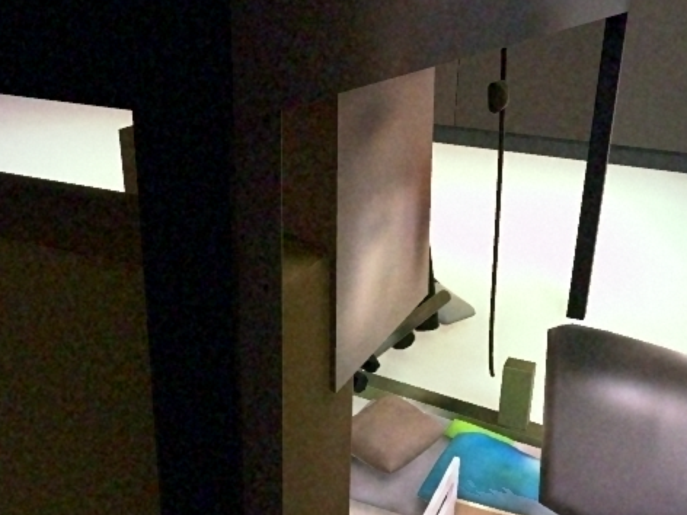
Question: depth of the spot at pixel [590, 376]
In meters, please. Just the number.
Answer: 0.340

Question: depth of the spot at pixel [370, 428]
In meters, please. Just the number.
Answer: 1.231

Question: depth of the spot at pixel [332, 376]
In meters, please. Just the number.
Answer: 0.398

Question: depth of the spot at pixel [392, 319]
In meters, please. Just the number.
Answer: 0.466

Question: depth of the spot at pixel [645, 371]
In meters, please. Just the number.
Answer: 0.339

